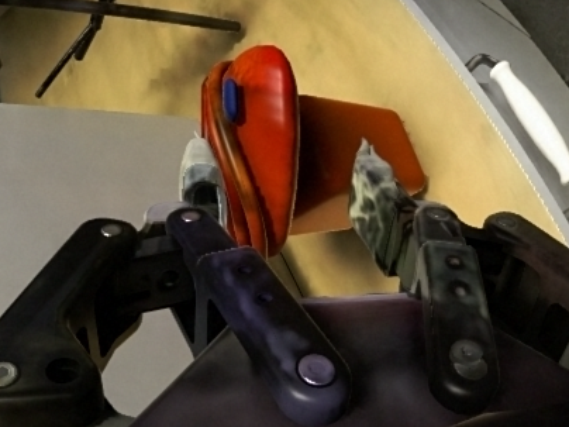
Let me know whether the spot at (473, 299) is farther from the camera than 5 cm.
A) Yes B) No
A
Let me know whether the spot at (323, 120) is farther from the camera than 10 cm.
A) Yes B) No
A
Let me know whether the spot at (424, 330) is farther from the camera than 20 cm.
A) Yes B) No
B
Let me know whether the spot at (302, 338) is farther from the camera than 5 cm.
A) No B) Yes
B
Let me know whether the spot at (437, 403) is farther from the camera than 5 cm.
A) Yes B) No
A
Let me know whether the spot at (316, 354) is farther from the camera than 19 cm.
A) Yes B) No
B
